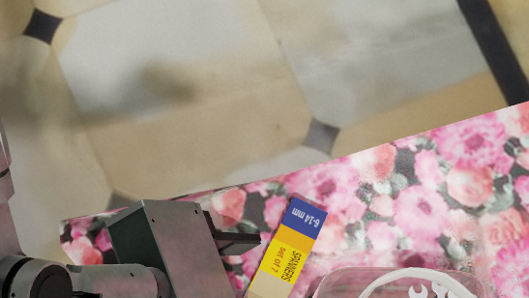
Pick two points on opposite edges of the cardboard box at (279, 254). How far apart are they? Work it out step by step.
Real size ≈ 3.7 cm
Opposite edges: (266, 248), (302, 266)
Size in pixels = √((302 − 266)² + (266 − 248)²) = 40 px
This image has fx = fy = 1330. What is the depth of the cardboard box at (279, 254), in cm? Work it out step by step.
Depth = focal length × real size ÷ size in pixels = 1330 × 3.7 ÷ 40 = 123.0 cm
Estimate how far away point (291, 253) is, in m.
1.235
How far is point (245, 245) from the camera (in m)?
1.216
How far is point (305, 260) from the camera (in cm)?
123.6
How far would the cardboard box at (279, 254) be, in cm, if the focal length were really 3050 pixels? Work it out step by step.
Depth = focal length × real size ÷ size in pixels = 3050 × 3.7 ÷ 40 = 282.1 cm
